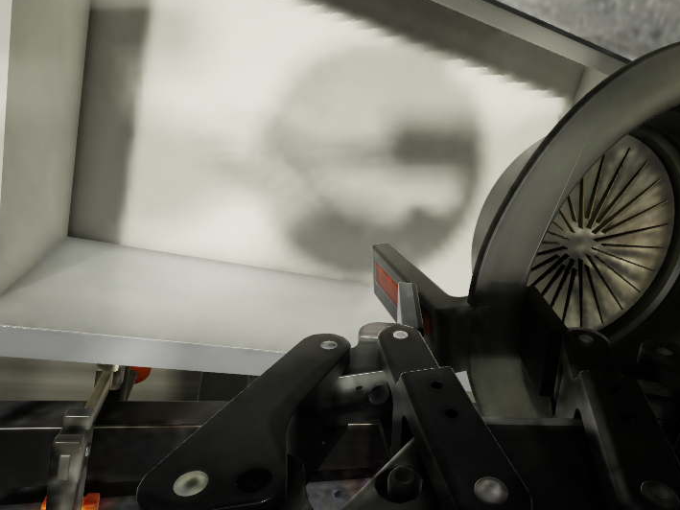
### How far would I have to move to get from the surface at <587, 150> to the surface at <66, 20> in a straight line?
Close to 32 centimetres.

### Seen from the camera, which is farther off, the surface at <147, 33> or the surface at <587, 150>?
That would be the surface at <147, 33>.

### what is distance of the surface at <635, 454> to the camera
About 7 centimetres from the camera.

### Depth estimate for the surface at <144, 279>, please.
Maybe 35 centimetres.

